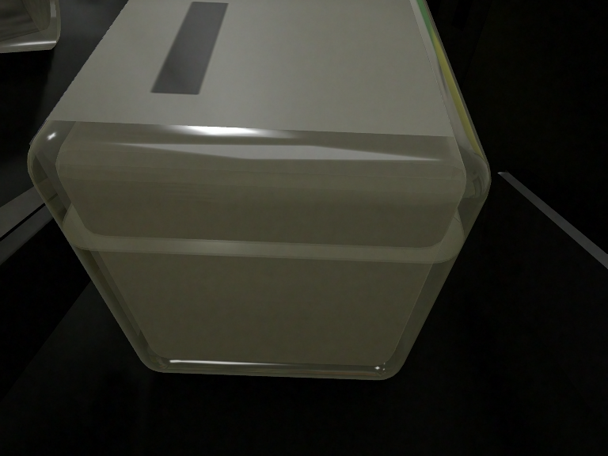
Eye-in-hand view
### Compute the depth of the point at (502, 252) in camera coordinates.
A. 2.9 cm B. 7.3 cm C. 4.6 cm
B.

### Which of these two is further from the camera: the point at (535, 206), the point at (456, 12)?
A. the point at (456, 12) B. the point at (535, 206)
A.

### Distance of the point at (257, 51) from the lens?
A. 9.9 cm B. 3.0 cm C. 1.7 cm D. 5.5 cm
D.

### what depth is the point at (366, 20) at
A. 6.2 cm B. 18.7 cm C. 32.5 cm D. 10.7 cm
A.

### Judge whether the point at (374, 26) lies more than 11 cm away from the camera.
A. Yes B. No
B.

### Work out how far the point at (81, 273) is from the camera's viewpoint.
A. 1.4 cm B. 3.1 cm C. 6.8 cm D. 14.6 cm
C.

